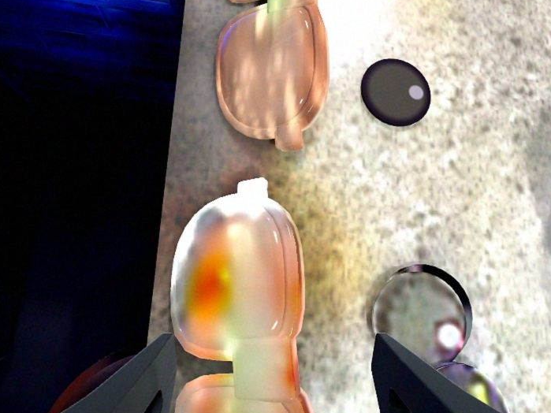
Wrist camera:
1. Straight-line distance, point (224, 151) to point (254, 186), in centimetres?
About 2.6 cm, straight-line.
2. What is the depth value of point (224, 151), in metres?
About 0.147 m from the camera.
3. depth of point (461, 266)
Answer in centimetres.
It's roughly 15.2 cm from the lens.
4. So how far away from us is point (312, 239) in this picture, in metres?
Maybe 0.145 m.
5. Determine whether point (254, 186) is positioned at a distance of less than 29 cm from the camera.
yes
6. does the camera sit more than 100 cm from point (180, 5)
no
